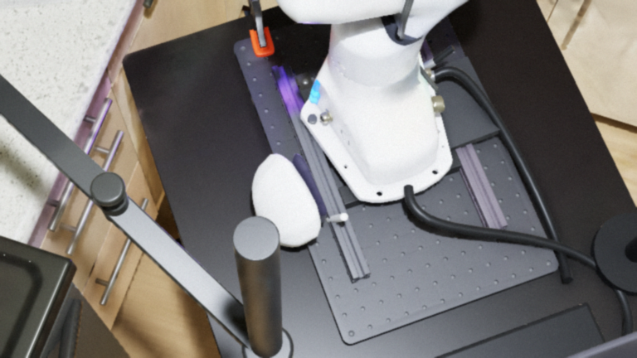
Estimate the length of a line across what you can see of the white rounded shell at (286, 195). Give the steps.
Physical span ≈ 11.4 cm
Opposite edges: (261, 163), (317, 235)
Span in the image = √((317 - 261)² + (235 - 163)²) = 91 px
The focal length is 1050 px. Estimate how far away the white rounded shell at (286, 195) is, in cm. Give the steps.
Distance from the camera = focal length · physical span / span in the image = 1050 · 11.4 / 91 = 131.5 cm
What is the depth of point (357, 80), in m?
1.261
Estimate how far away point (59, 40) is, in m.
1.389
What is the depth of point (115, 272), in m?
1.790
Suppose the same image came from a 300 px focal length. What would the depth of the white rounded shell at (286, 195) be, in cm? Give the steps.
Distance from the camera = focal length · physical span / span in the image = 300 · 11.4 / 91 = 37.6 cm
